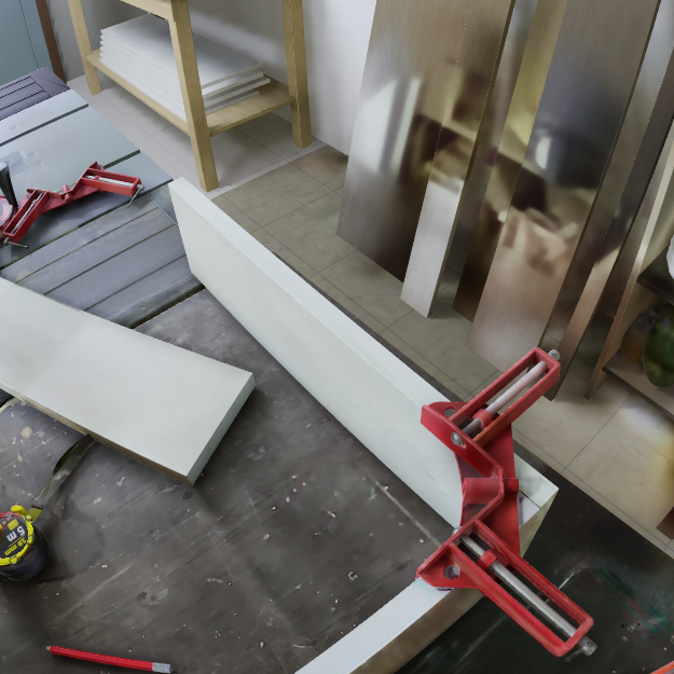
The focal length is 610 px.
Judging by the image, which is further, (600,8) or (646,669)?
(600,8)

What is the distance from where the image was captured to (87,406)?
0.55m

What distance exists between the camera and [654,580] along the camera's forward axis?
418 mm

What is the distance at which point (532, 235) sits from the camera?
144.6cm

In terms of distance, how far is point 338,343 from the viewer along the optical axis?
457 millimetres

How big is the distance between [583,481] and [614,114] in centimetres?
89.9

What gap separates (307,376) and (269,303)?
0.08 metres

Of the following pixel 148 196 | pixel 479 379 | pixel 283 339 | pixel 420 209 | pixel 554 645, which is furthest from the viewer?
pixel 420 209

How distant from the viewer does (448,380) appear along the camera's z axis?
1.68 m

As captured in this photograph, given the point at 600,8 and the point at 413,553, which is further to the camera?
the point at 600,8

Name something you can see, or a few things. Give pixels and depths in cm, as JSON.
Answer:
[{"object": "white board", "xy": [49, 357], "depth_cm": 59.1}, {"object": "red corner clamp", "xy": [36, 207], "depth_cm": 77.2}]

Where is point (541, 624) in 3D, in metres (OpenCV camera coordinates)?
(0.106, 0.156, 0.286)

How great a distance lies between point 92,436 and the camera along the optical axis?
53.9cm

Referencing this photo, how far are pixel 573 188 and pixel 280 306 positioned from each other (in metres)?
1.04

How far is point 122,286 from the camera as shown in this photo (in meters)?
0.69

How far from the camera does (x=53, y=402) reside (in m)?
0.55

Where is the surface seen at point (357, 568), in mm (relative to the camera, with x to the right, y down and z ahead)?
(14, 183, 455)

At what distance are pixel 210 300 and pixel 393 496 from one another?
306mm
